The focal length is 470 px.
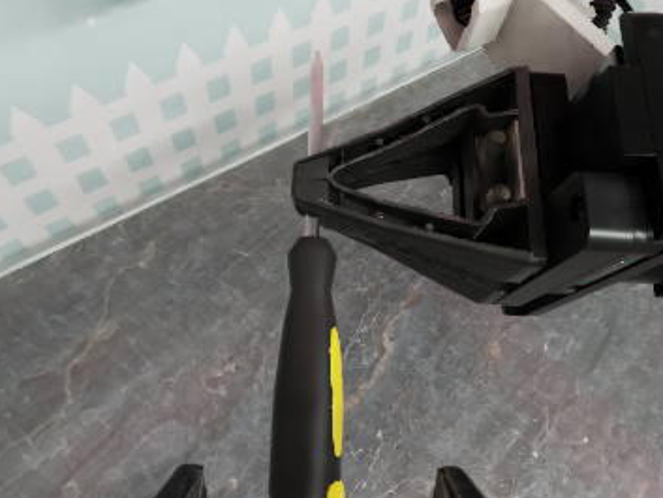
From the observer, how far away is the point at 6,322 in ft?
1.593

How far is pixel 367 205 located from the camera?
0.523ft

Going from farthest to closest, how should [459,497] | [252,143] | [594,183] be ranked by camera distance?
1. [252,143]
2. [594,183]
3. [459,497]

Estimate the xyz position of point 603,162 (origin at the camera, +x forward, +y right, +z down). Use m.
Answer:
(0.123, 0.068, -0.021)

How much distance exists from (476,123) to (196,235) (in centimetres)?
45.4

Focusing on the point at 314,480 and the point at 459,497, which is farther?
the point at 314,480

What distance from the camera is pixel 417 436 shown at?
44.5cm

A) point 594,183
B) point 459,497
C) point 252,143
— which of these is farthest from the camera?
point 252,143

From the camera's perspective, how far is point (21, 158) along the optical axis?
0.481 m

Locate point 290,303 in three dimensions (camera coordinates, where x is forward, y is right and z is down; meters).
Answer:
(0.149, -0.014, 0.018)

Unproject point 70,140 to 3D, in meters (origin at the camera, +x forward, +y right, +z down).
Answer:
(0.500, -0.285, -0.117)

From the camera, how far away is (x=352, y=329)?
1.647 ft

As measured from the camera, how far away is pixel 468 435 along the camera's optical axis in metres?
0.449

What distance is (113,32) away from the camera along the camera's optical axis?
45.4 centimetres

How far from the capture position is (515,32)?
0.189 m

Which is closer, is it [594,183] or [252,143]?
[594,183]

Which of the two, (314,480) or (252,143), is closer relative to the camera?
(314,480)

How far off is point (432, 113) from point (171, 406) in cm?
39.7

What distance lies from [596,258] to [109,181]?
56.6 centimetres

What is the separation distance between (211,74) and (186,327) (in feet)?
0.969

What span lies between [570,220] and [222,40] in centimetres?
50.2

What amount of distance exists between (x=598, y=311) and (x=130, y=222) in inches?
21.61

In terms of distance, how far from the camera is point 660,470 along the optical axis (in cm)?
44.1
